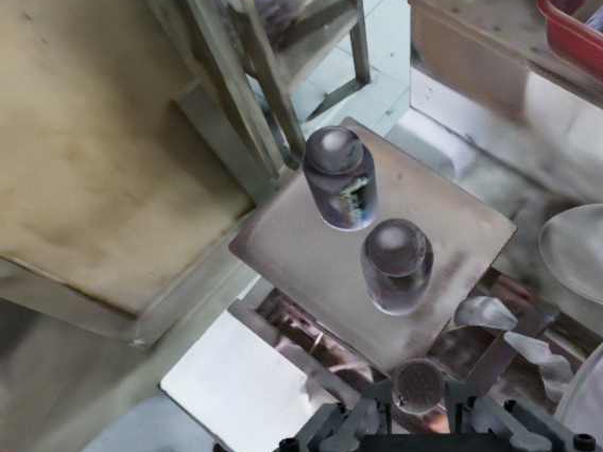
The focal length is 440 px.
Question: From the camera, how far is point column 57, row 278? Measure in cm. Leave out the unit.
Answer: 120.4

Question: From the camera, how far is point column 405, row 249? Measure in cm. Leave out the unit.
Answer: 25.7

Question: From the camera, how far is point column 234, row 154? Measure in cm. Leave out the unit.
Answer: 134.0

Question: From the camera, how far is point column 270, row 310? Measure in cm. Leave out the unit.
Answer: 53.3

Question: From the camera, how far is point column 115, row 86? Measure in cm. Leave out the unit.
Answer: 107.2

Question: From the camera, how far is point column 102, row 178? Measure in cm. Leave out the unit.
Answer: 115.3

